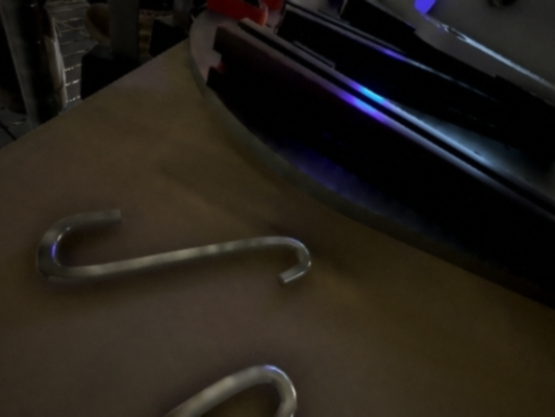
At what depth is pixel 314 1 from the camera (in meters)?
0.31

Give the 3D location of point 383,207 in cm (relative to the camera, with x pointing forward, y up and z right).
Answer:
(11.5, 0.0, 4.2)

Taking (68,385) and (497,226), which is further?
(497,226)

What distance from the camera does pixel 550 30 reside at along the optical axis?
18.9 cm

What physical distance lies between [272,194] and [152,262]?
5.0 centimetres

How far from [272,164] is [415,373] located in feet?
0.28

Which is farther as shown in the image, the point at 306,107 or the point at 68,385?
the point at 306,107

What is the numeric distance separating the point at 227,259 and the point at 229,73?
0.08 m

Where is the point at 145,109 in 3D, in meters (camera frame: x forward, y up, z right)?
(0.115, 0.038, -0.051)

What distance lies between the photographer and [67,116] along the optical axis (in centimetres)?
9.9

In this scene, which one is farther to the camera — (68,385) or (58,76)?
(58,76)

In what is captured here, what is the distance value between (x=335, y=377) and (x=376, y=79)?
0.571 ft

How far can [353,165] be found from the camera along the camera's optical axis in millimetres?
118

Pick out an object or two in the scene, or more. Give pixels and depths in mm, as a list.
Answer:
- steel hook (295,273): 84 mm
- wire shoe rack (44,107): 265 mm

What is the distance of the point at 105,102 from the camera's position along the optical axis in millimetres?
110

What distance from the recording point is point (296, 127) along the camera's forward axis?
0.12m

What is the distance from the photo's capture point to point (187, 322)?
0.233 ft

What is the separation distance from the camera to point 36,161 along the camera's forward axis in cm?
8.5
